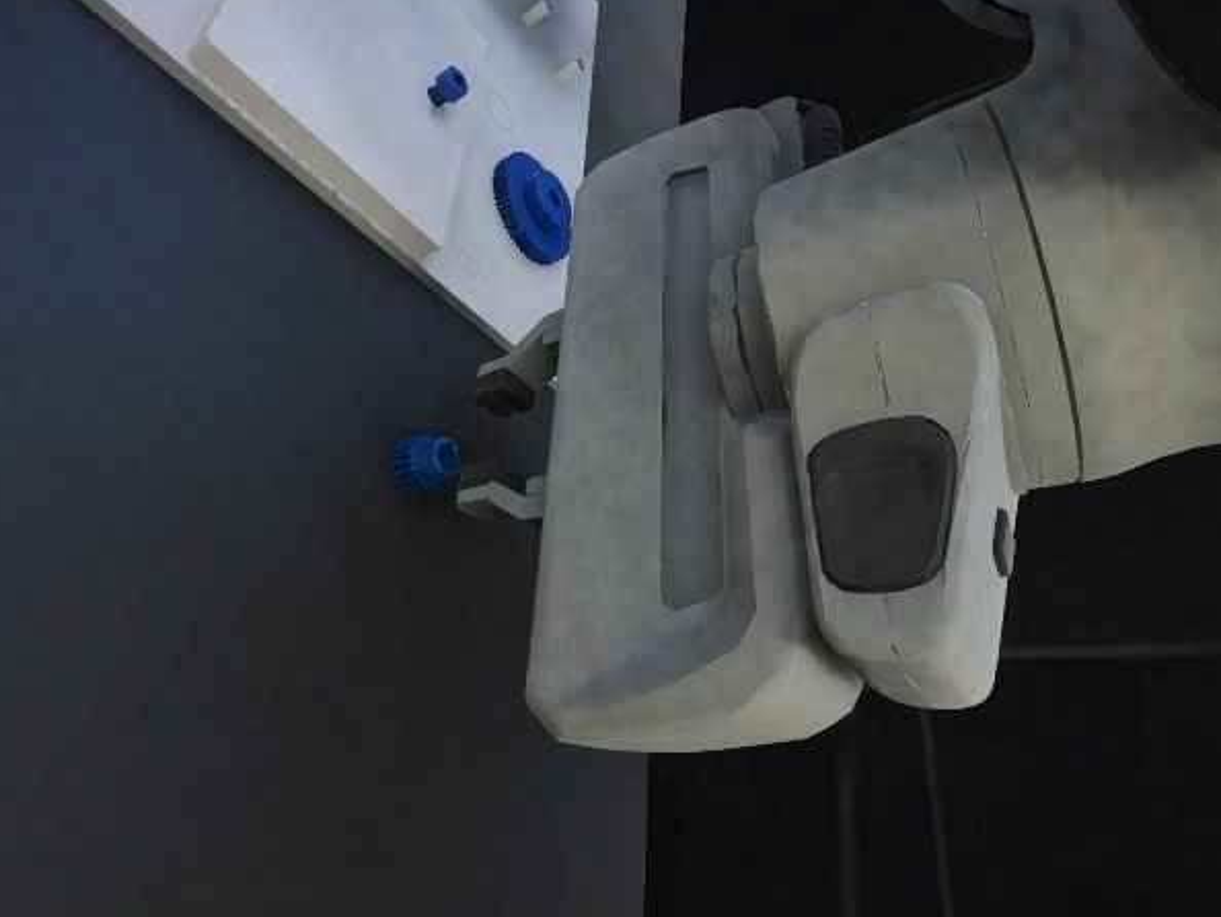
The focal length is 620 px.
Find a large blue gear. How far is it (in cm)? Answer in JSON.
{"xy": [531, 194], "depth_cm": 33.6}
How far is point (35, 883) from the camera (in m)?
0.138
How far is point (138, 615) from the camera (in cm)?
16.4
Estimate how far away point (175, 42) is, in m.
0.201
